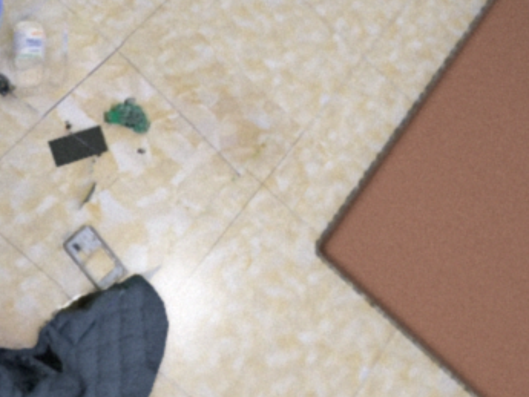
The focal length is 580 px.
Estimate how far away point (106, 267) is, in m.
1.30
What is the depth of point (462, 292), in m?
1.47
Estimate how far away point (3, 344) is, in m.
1.20
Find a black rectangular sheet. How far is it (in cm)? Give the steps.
Location: (94, 143)
Edges: (52, 154), (102, 137)
Apparent size = √((102 - 52)² + (154 - 137)²) = 53 px
Real size ≈ 12.1 cm
Distance = focal length × real size / apparent size = 580 × 12.1 / 53 = 132.4 cm
